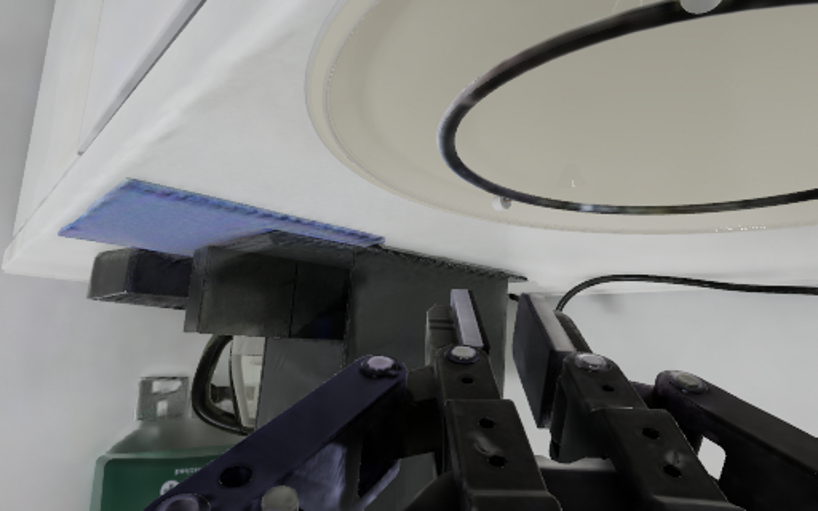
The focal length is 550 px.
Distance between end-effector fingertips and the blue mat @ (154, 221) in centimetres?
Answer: 33.3 cm.
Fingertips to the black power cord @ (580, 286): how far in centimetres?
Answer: 45.0 cm from the fingertips.
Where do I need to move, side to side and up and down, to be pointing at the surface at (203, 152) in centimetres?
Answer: Just 12.6 cm left and 3.2 cm up.
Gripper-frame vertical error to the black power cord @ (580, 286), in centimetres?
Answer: In the end effector's frame, the vertical correction needed to align with the black power cord @ (580, 286) is 15.5 cm down.
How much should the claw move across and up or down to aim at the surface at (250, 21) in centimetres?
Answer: Adjust 7.2 cm left and 8.5 cm up.
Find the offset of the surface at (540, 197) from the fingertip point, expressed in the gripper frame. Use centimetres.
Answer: 3.9 cm right, 1.1 cm up and 11.3 cm forward from the fingertips.
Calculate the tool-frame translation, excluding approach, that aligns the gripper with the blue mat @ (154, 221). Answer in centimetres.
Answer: To line the gripper up with the blue mat @ (154, 221) in its own frame, it should move 21.8 cm left and 4.0 cm down.
